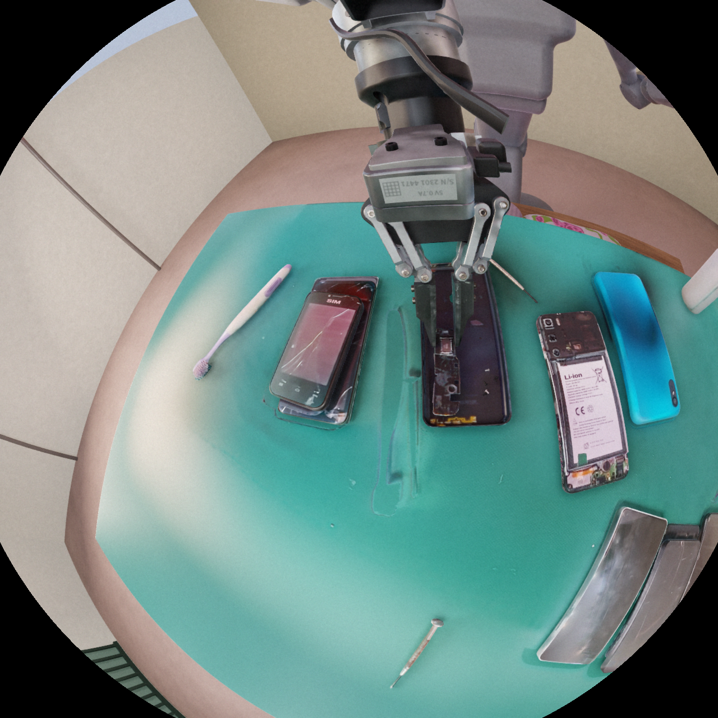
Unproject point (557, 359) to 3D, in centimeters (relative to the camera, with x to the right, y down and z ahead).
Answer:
(17.8, 0.1, 20.6)

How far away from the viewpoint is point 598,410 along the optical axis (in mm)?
177

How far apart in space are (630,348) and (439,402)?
8.31 inches

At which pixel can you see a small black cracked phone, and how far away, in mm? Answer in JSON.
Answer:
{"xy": [315, 354], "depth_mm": 254}

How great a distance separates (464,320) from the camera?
0.632 ft

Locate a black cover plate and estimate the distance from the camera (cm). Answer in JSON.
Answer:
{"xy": [446, 345], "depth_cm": 21.8}

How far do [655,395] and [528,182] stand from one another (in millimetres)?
1831

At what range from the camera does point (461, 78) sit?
81 mm

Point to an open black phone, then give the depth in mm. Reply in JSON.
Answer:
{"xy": [600, 455], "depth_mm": 163}

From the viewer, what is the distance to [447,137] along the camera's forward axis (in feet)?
0.280

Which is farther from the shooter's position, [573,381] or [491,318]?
[491,318]

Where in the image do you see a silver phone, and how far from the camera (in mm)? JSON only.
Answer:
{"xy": [623, 520], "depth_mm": 131}

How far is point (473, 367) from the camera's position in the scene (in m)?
0.234

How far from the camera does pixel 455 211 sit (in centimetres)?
9.0

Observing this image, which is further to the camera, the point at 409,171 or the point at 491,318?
the point at 491,318

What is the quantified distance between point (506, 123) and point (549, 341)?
20.4 centimetres

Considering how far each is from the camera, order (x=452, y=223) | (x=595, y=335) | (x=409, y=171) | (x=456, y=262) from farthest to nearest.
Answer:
(x=595, y=335) > (x=456, y=262) > (x=452, y=223) > (x=409, y=171)

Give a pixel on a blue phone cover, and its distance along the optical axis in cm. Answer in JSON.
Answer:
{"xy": [644, 343], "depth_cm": 17.5}

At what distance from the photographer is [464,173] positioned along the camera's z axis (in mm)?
76

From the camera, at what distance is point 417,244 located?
178mm

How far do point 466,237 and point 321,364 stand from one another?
16.1 centimetres

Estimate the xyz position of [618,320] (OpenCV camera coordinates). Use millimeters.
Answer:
(264, -40, 193)
